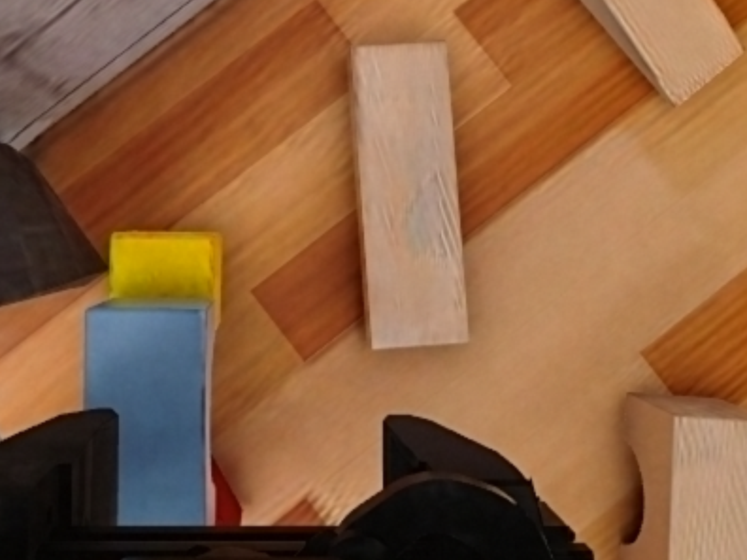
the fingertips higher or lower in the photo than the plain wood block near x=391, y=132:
lower
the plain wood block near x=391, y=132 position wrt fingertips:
0.039 metres to the right, 0.078 metres up, 0.069 metres forward
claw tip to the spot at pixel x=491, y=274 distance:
0.117 metres
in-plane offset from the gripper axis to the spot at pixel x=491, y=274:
0.073 metres to the right, 0.035 metres up
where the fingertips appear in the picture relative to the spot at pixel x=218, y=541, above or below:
above
